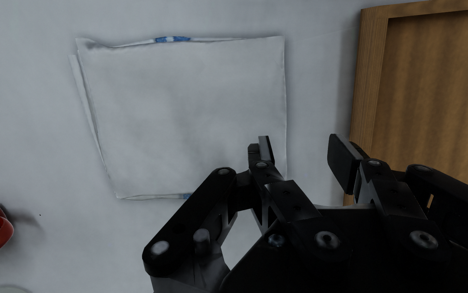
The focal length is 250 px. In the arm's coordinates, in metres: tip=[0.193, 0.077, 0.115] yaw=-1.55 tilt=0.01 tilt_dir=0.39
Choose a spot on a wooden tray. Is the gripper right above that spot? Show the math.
Wooden tray: pixel (369, 30)
Where the gripper would land: (282, 122)
Gap right in the picture ≈ 0.056 m
Gap up in the picture ≈ 0.070 m
Picture right, in the arm's axes = (cos(yaw), sin(yaw)) = (cos(-1.55), sin(-1.55)) = (0.021, -1.000)
Picture up, in the arm's axes = (-sin(yaw), cos(yaw)) = (1.000, 0.021)
Move = gap right * picture right + gap up * picture up = 0.056 * (0.021, -1.000) + 0.070 * (1.000, 0.021) = (0.071, -0.055) m
Target = tip + move = (0.193, 0.077) + (0.071, -0.055) = (0.264, 0.022) m
Distance to move = sqrt(0.071^2 + (-0.055)^2) = 0.090 m
Lined up (within 0.02 m)? 0.090 >= 0.02, so no
